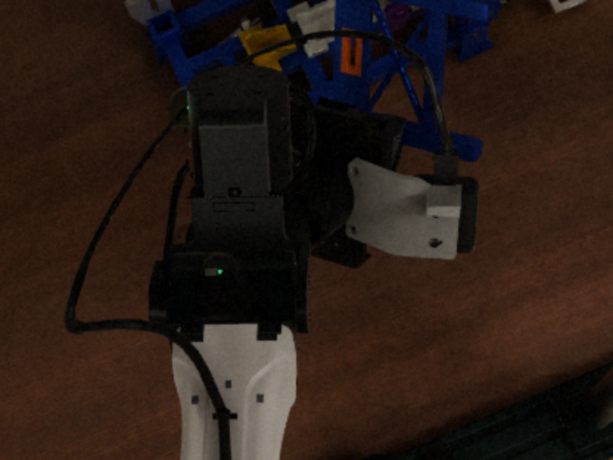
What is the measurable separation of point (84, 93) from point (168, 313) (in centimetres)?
42.4

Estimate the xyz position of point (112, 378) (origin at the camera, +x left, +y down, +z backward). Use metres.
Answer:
(0.141, 0.108, -1.231)

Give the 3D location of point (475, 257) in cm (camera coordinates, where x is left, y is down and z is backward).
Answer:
(-12.1, 2.0, -123.5)

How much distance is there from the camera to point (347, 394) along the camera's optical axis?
1.218 meters

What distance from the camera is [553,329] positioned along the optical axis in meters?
1.220

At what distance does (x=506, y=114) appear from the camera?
4.125 feet

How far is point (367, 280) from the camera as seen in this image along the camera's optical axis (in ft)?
4.054

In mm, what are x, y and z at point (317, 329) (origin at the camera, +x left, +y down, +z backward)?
(-8, 72, -1230)

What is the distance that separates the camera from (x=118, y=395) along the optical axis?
48.33 inches

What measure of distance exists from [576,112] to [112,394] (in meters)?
0.393

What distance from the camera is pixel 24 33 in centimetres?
129.5

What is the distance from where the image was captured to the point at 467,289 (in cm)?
123.0

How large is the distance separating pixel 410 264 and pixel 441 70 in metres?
0.190

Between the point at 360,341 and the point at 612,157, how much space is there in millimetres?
224

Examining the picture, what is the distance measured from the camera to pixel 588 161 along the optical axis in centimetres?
124.6

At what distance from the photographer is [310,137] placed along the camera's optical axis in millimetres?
976
